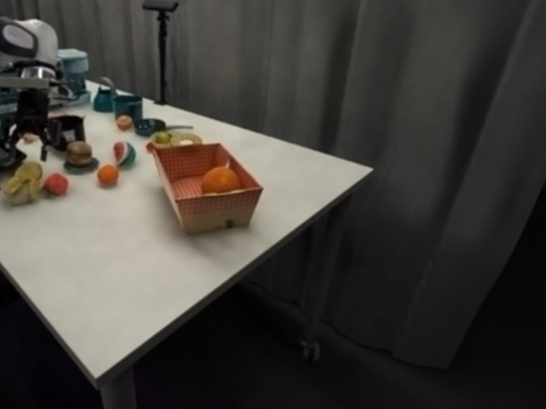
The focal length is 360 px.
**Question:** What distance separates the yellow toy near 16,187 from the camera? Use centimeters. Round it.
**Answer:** 71 cm

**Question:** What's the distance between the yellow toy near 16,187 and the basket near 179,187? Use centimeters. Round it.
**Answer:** 38 cm

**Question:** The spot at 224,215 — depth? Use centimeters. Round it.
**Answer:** 74 cm

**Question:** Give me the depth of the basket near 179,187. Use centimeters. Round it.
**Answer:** 87 cm

